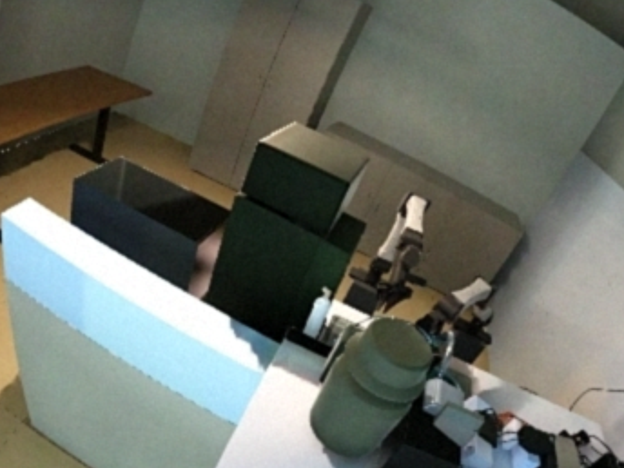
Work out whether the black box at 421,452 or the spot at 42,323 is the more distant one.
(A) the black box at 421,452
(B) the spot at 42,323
(B)
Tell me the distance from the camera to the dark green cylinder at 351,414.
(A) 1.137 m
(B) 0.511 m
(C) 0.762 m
(C)
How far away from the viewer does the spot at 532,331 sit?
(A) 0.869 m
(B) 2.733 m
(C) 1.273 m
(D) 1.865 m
(B)
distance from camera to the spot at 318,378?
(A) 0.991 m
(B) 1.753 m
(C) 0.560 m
(A)
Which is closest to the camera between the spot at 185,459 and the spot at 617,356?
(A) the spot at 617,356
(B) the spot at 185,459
(B)
